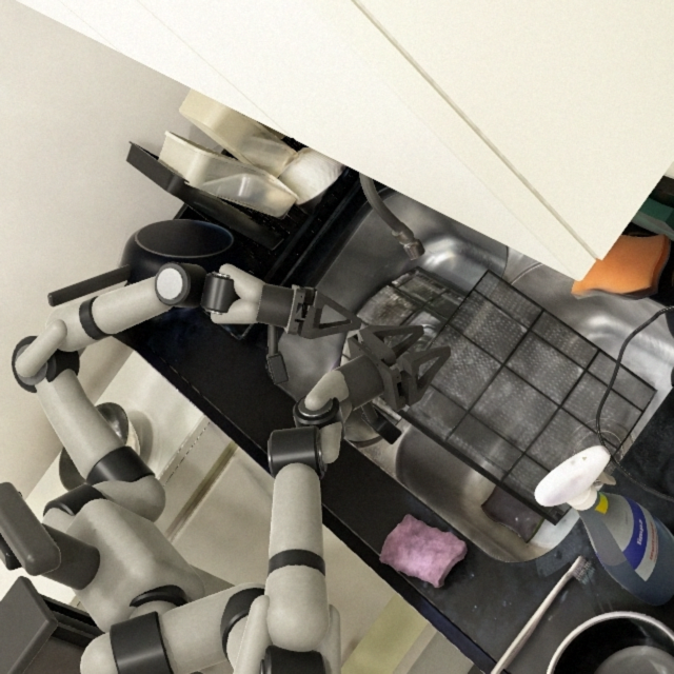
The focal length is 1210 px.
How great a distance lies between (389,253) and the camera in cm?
209.4

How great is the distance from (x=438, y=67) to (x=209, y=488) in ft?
5.103

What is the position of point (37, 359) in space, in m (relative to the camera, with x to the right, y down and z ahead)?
(-0.451, 0.034, 1.820)

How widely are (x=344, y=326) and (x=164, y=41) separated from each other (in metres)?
0.777

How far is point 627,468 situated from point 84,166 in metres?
1.060

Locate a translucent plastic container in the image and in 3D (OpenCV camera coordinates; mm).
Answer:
(202,162), at (-208, -270, 1875)

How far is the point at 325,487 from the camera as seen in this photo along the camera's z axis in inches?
70.27

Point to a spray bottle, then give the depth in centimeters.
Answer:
(637, 568), 131.0 centimeters

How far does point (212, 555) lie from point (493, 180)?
1591 millimetres

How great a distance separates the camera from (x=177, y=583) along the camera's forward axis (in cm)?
155.5

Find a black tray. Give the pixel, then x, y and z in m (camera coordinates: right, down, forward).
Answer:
(147, 166), at (-0.306, -0.275, 1.956)

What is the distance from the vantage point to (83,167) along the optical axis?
204.4 cm

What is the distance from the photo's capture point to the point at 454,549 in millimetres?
1564

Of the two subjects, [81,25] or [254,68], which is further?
[81,25]

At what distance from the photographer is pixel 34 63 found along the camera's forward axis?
192.8cm

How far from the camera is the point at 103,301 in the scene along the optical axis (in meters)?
1.789

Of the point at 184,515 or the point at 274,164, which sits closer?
the point at 274,164

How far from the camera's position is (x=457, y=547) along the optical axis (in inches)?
61.71

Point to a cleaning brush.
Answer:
(576, 570)

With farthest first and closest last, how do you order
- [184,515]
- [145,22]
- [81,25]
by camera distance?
[184,515], [81,25], [145,22]

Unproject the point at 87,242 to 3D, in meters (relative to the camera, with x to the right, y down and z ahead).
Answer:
(-0.433, -0.164, 2.103)
